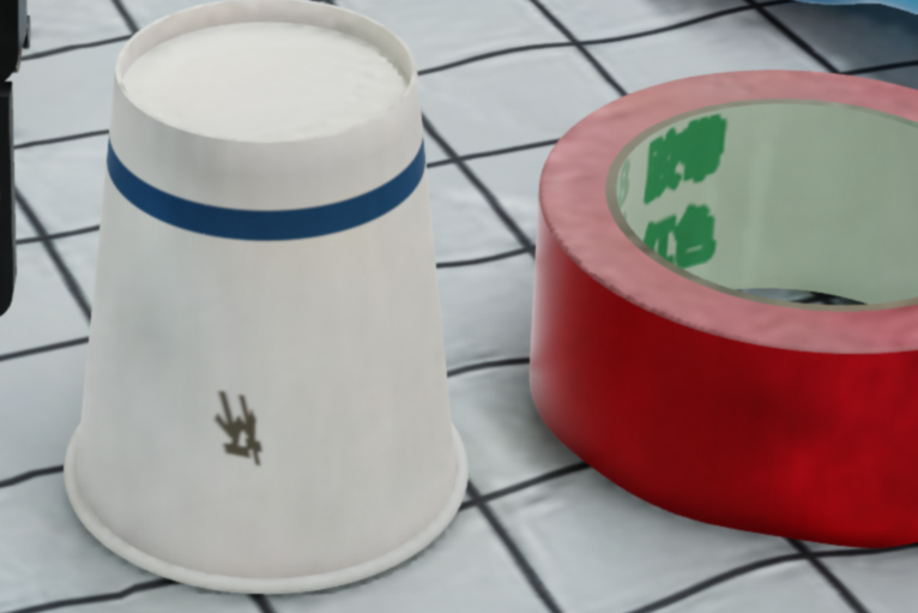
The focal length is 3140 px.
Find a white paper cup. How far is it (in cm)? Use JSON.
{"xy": [273, 386], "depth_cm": 52.7}
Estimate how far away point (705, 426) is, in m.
0.546
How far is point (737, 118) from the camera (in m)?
0.606
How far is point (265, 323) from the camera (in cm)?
52.3
